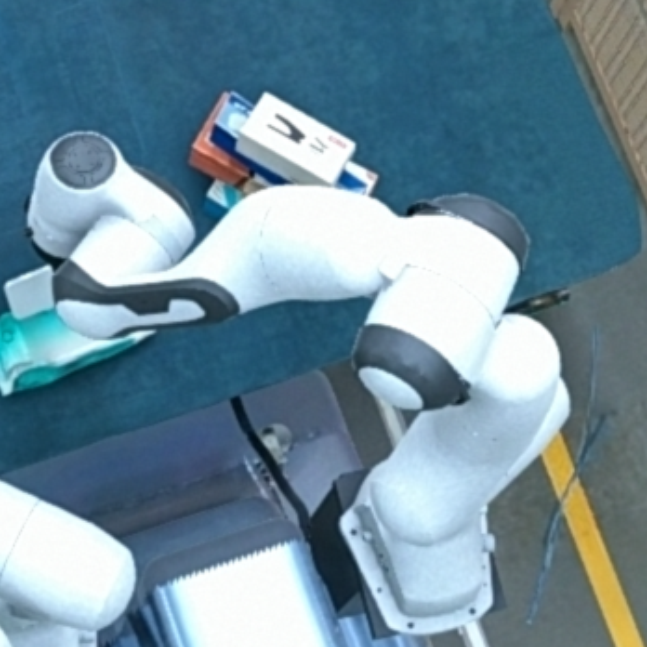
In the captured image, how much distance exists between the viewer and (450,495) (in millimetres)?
2017

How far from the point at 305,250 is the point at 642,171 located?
1.695 meters

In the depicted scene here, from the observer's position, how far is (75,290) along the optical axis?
198.0cm

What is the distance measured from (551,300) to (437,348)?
0.860 m

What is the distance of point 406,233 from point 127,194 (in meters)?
0.346

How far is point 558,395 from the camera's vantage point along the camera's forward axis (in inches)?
82.52

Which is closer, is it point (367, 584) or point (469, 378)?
point (469, 378)

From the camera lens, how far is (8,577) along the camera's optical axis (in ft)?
6.397

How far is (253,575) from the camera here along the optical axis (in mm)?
2354

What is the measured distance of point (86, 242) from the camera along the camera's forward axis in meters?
2.016

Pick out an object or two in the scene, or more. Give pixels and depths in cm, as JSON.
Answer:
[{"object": "white box", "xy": [313, 162], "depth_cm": 233.4}]

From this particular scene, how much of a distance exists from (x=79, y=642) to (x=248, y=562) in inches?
9.25

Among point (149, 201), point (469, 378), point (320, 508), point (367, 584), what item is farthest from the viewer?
point (320, 508)

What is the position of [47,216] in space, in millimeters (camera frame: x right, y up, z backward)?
(-295, 115, -2049)

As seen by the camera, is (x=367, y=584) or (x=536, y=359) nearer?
(x=536, y=359)

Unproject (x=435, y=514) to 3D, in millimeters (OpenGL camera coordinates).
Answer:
(118, -200, -2030)

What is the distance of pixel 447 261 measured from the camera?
1.782m

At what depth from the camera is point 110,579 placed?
1.957 m
